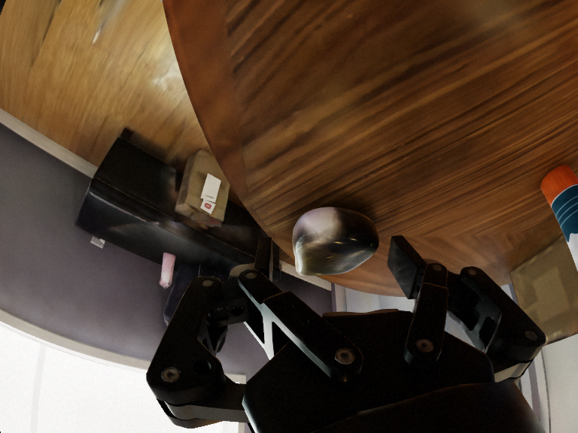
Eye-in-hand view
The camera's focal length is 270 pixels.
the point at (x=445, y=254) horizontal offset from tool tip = 11.2 cm right
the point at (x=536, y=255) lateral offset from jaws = 26.8 cm right
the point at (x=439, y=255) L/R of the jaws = right
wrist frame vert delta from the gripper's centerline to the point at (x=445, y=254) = 2.9 cm down
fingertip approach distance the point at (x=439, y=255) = 3.2 cm
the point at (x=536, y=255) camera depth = 22.5 cm
